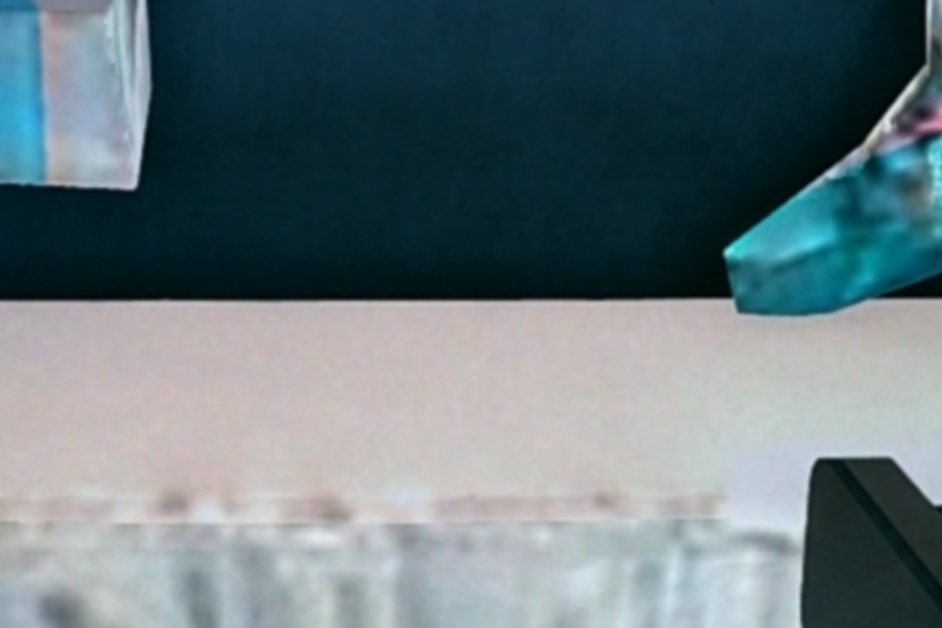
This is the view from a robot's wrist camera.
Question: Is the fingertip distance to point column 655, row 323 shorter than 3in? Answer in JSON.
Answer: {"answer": false}

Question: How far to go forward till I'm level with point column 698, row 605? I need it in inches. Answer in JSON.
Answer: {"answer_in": 1.5}

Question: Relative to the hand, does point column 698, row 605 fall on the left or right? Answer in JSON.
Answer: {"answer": "right"}

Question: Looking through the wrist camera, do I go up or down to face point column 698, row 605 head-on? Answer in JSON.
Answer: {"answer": "down"}

